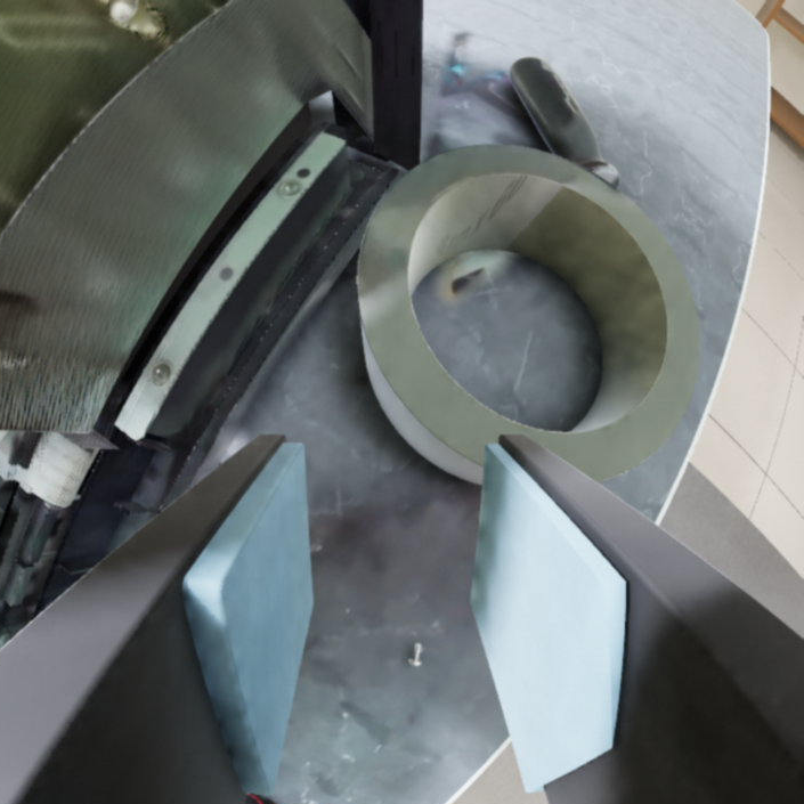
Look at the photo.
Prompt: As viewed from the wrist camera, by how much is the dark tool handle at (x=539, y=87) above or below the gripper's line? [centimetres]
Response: up 16.6

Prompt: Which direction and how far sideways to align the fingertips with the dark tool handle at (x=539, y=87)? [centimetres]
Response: right 8.3

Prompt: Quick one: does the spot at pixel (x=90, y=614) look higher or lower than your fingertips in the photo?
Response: lower

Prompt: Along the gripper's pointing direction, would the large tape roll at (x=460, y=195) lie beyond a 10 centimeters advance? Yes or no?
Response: no

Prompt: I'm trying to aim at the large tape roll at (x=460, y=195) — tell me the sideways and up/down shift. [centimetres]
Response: right 2.6, up 7.7

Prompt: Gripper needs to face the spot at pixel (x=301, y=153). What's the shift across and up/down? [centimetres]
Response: left 2.8, up 9.3

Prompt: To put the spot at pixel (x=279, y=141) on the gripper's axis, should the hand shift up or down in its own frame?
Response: up

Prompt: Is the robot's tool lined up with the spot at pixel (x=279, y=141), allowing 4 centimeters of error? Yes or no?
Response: no

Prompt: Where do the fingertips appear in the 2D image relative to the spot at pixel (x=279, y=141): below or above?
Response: below

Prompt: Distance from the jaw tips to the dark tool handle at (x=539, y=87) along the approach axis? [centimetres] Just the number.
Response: 14.8

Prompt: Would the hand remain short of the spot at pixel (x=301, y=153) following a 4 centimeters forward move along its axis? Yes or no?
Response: yes

